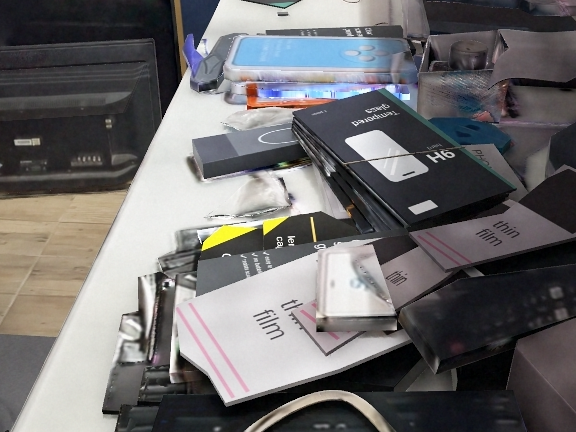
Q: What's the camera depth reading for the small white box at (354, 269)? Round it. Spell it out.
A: Seventeen inches.
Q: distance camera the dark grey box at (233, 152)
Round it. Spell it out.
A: Twenty-five inches.
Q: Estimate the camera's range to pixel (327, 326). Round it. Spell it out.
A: Sixteen inches.
